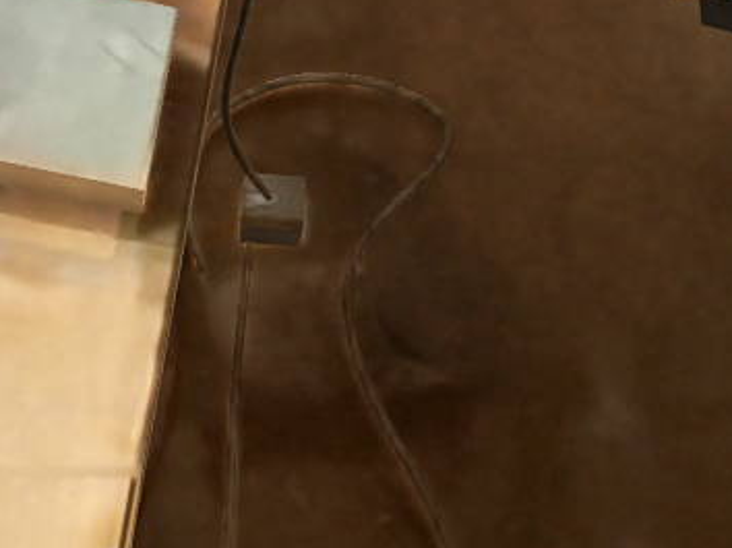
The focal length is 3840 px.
If I'm looking through this camera, how far away is the surface at (180, 412)? Answer: 3.08 m
Report the depth value at the surface at (472, 48). Answer: 3.27 m
At what distance from the camera does the surface at (203, 251) appear? Answer: 3.15 m
I want to know how far the surface at (422, 387) is from the camera. Answer: 3.11 m
I want to know how far the surface at (728, 75) is from the camera. Answer: 3.28 m
Is the surface at (408, 125) nearer than 2.1 m to the camera or not? Yes or no? Answer: no
Calculate the distance from the surface at (344, 187) to the surface at (180, 412). Answer: 0.25 m
